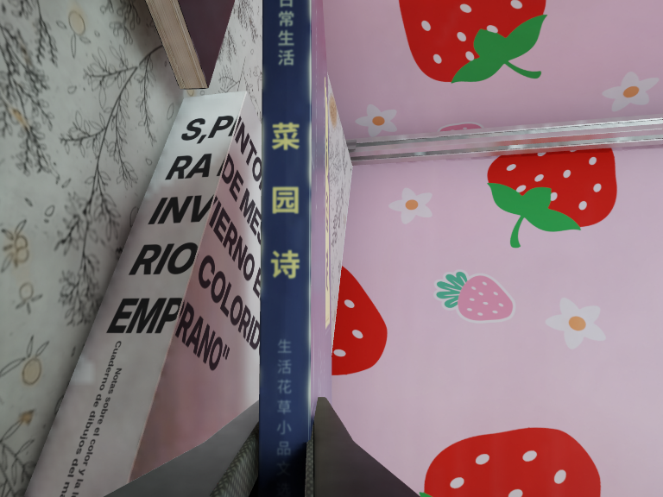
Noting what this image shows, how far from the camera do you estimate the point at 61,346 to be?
7.50 inches

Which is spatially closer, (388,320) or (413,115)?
(388,320)

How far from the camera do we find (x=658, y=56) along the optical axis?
63.2 centimetres

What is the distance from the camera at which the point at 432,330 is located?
2.065 ft

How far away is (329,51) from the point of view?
0.677 meters

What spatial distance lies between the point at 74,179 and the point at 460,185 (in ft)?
2.026

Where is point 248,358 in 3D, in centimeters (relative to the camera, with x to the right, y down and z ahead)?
(-4.2, 5.6, 26.3)

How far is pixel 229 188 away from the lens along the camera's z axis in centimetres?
24.8

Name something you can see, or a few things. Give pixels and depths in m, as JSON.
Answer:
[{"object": "dark blue book", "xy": [305, 264], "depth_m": 0.096}]

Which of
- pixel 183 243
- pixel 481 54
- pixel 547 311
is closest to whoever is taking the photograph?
pixel 183 243

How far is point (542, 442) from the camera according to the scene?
538 mm

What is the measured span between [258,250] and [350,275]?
420 millimetres

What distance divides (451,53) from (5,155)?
1.958 feet

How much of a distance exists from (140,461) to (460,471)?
0.445 meters

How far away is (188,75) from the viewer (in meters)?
0.247

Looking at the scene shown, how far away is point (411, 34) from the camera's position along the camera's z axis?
0.643m

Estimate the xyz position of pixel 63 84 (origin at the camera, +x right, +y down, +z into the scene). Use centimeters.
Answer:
(-10.2, -6.2, 19.6)

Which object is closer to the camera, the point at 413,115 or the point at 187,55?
the point at 187,55
